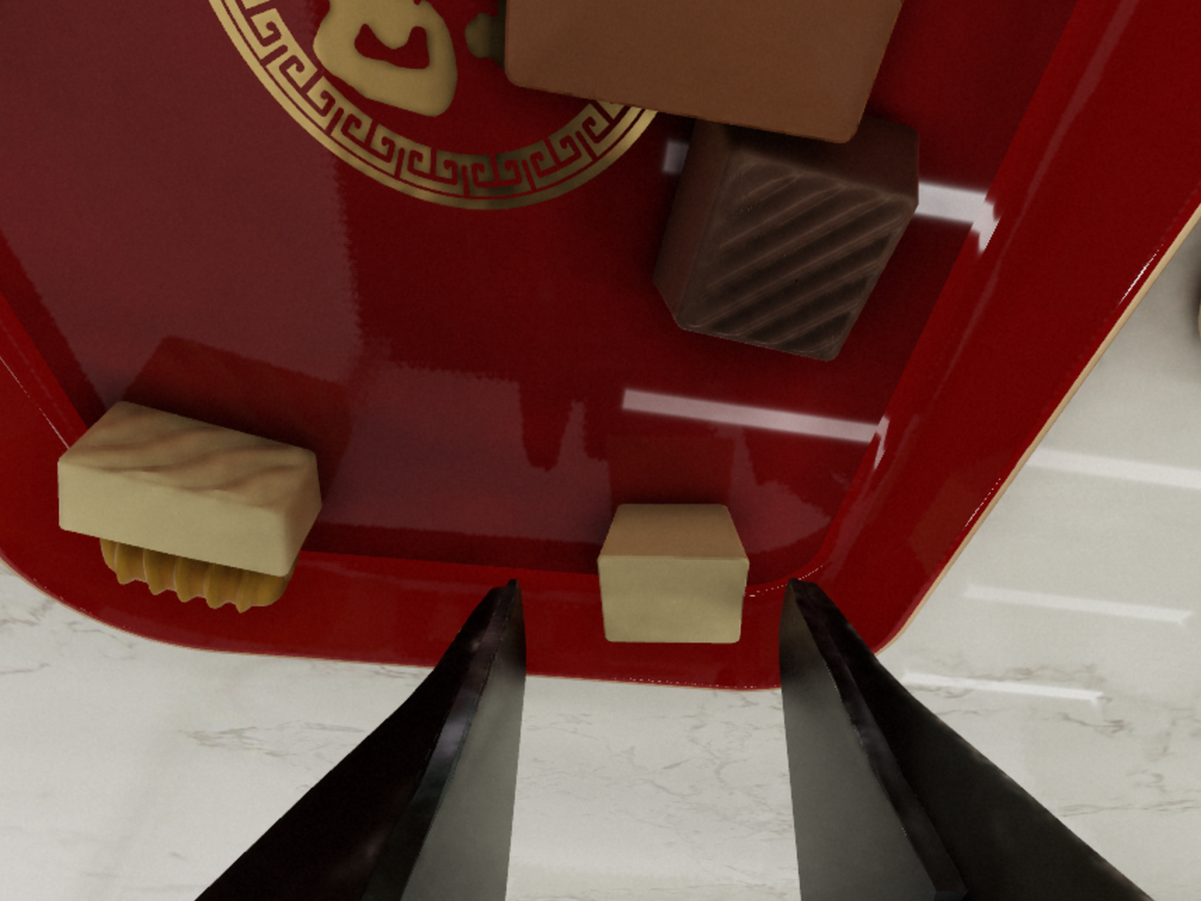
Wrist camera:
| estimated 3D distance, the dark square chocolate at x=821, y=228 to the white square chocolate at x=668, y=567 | 63 mm. |
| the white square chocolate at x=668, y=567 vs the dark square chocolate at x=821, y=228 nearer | The dark square chocolate. |
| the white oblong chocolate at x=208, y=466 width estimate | 24 mm. |
